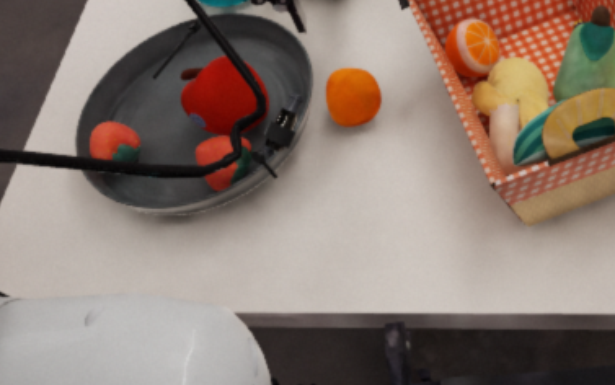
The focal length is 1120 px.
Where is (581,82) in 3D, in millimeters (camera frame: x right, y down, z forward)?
(234, -94, 945)

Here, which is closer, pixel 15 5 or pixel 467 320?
pixel 467 320

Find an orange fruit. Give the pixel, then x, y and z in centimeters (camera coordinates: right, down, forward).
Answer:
(349, 98), at (4.0, -8.8, 104.7)

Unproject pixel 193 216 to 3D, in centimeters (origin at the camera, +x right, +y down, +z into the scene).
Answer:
(-10.8, 2.2, 107.4)

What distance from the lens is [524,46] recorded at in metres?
1.061

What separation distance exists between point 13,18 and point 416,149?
1.817 metres

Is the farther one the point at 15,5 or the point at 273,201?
the point at 15,5

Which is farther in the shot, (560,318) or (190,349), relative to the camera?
(560,318)

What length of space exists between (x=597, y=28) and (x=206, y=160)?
0.371m

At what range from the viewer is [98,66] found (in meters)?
1.250

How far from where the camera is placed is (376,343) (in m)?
1.823

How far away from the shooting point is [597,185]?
91.5cm

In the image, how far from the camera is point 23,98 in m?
2.453

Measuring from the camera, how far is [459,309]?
92.2 cm

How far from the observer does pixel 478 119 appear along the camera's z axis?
101.0cm

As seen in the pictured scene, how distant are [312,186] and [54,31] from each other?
1.656 meters

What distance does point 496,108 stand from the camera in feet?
3.159

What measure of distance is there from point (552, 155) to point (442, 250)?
0.150m
